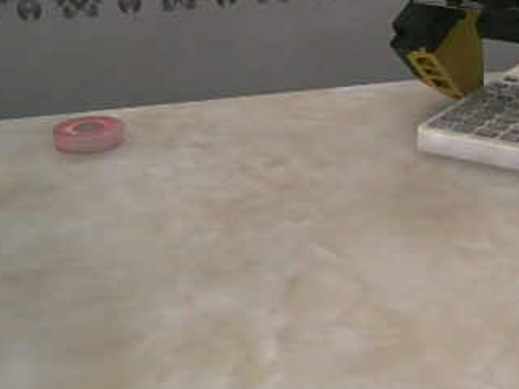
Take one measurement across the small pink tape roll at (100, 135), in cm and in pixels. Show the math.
Physical size ≈ 3.7 cm
Endpoints: (53, 135), (126, 135)
Apparent size = 126 − 53 = 73 px
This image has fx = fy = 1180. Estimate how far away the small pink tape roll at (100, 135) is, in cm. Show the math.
Depth = focal length × physical size ÷ apparent size = 1180 × 3.7 ÷ 73 = 59.8 cm
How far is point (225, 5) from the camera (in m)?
0.75
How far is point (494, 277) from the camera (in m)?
0.48
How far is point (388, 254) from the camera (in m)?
0.50
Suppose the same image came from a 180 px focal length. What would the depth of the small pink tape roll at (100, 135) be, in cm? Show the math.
Depth = focal length × physical size ÷ apparent size = 180 × 3.7 ÷ 73 = 9.1 cm
